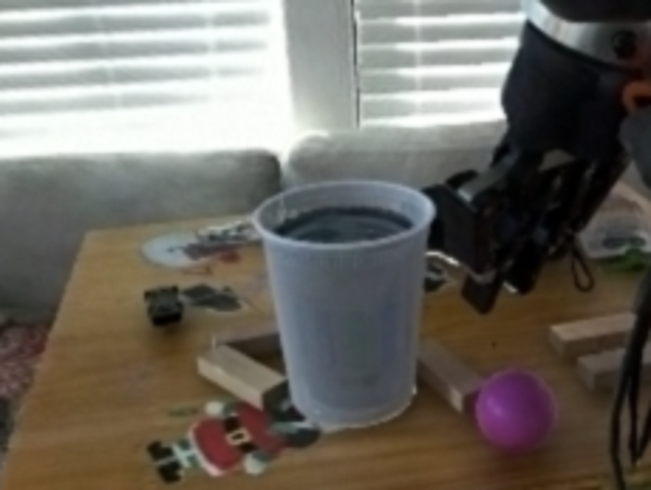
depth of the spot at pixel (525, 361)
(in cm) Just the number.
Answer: 62.4
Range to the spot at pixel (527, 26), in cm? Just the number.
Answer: 39.6
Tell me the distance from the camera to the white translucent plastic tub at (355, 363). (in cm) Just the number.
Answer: 54.0
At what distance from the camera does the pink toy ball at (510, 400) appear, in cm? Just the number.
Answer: 50.5
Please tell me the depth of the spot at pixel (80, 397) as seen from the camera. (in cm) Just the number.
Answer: 63.0
